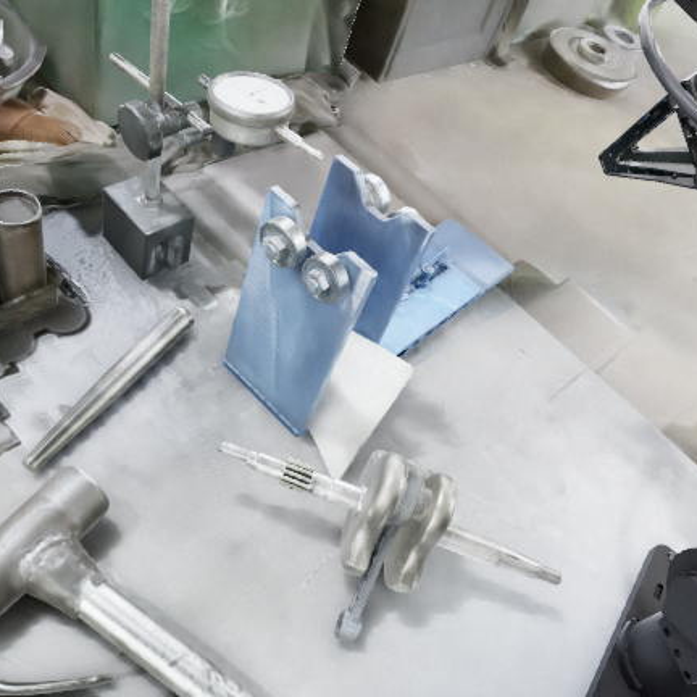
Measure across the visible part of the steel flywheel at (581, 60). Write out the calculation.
Actual size ≈ 15.1 cm
Endpoints: (545, 42), (630, 85)
Size in pixels = √((630 − 545)² + (85 − 42)²) = 95 px
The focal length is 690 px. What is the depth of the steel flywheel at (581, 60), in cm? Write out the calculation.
Distance = focal length × actual size ÷ size in pixels = 690 × 15.1 ÷ 95 = 109.7 cm
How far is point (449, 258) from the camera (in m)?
0.729
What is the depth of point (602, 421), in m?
0.654
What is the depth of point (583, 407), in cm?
65.9
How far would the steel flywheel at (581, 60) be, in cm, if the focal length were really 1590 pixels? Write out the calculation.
Distance = focal length × actual size ÷ size in pixels = 1590 × 15.1 ÷ 95 = 252.7 cm
